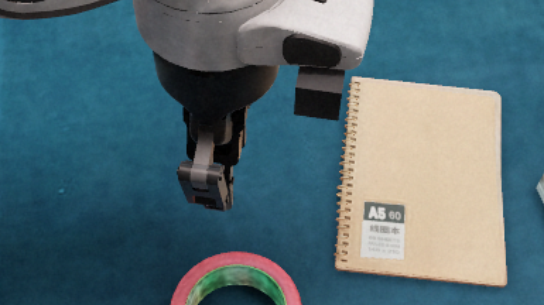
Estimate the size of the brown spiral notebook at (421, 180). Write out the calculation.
Actual size: about 15.1 cm
Edges: (339, 172), (501, 189)
Size in pixels = sqrt((501 - 339)^2 + (189 - 172)^2) = 163 px
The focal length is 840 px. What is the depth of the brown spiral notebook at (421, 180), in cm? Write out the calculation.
Depth = focal length * actual size / size in pixels = 840 * 15.1 / 163 = 77.8 cm
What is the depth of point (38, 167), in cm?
76.4
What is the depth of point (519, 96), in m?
0.845
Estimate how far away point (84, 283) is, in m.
0.704
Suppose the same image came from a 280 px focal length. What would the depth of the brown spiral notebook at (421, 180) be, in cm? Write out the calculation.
Depth = focal length * actual size / size in pixels = 280 * 15.1 / 163 = 25.9 cm
